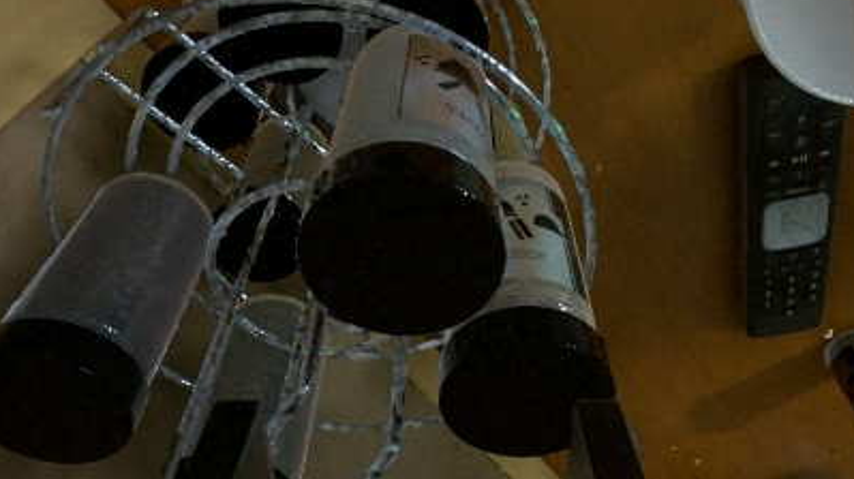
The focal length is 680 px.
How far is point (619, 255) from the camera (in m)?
0.44
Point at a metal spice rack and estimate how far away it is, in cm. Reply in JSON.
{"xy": [315, 95], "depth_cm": 36.1}
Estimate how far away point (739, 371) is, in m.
0.50
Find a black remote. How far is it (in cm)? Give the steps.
Position in the image: (797, 140)
Endpoints: (742, 194), (836, 194)
Size in the image = 836 - 742 = 94 px
True size ~ 5.0 cm
Depth = focal length * true size / size in the image = 680 * 5.0 / 94 = 36.2 cm
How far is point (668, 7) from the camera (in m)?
0.34
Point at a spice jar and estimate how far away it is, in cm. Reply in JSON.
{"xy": [135, 257], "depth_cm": 20.2}
